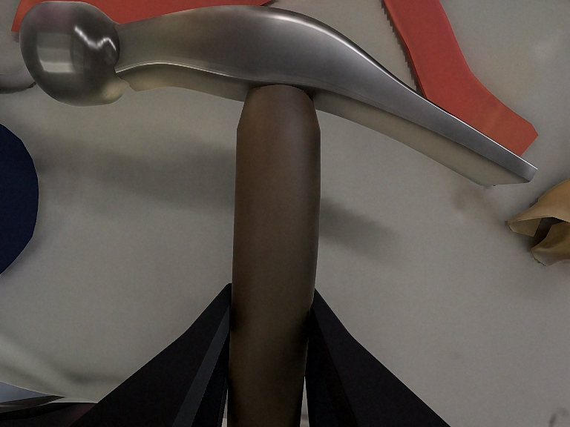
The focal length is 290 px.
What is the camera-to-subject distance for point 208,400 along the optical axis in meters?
0.084

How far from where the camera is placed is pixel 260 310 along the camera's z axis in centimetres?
8.1

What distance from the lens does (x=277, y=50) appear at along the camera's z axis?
7.8 centimetres

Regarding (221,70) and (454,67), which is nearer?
(221,70)

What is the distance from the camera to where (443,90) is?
145 millimetres

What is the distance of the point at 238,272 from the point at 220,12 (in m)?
0.070

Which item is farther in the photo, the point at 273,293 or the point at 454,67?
the point at 454,67

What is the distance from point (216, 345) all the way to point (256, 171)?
0.151ft

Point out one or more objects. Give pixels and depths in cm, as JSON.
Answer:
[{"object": "hammer", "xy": [278, 175], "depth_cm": 7.8}]

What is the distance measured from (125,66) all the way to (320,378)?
105 mm

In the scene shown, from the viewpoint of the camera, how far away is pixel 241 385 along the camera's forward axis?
85 mm

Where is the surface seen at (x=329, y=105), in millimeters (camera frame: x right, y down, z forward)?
(14, -33, 90)

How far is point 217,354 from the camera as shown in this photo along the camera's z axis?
7.5 cm

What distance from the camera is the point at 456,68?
0.145m

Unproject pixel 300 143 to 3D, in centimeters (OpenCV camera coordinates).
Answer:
(0.4, -1.9, 8.0)

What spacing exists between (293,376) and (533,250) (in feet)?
0.480

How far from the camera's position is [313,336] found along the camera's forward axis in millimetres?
83
